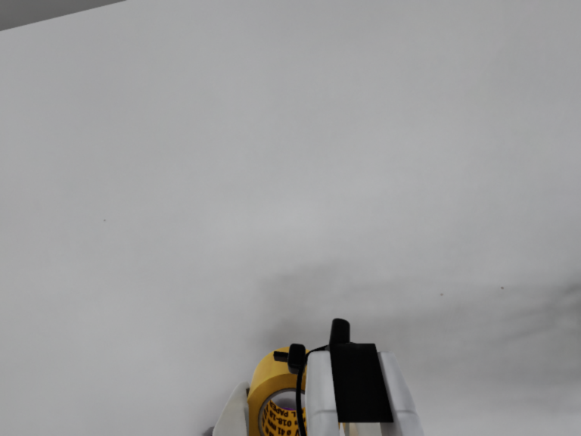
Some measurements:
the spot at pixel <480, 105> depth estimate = 13.6 cm
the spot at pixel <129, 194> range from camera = 13.9 cm
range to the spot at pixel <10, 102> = 13.8 cm
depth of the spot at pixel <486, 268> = 13.8 cm
